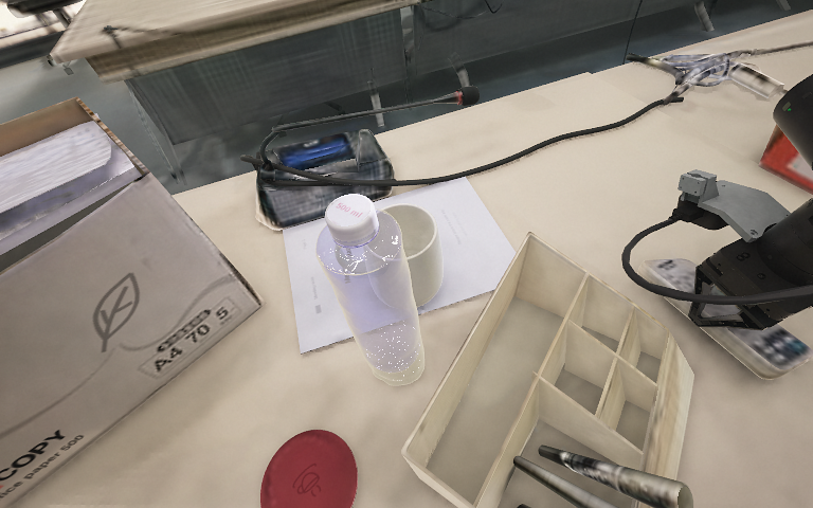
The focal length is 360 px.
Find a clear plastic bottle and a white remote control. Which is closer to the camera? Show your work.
Clear plastic bottle: pixel (366, 294), depth ≈ 23.5 cm
White remote control: pixel (762, 347), depth ≈ 33.2 cm
Compare the depths: 23.5 < 33.2
Answer: clear plastic bottle
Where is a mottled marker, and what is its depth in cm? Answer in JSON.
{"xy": [632, 478], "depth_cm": 24.9}
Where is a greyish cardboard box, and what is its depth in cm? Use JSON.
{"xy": [168, 289], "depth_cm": 34.7}
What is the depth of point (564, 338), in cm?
32.8
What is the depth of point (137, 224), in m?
0.298
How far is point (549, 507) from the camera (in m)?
0.305
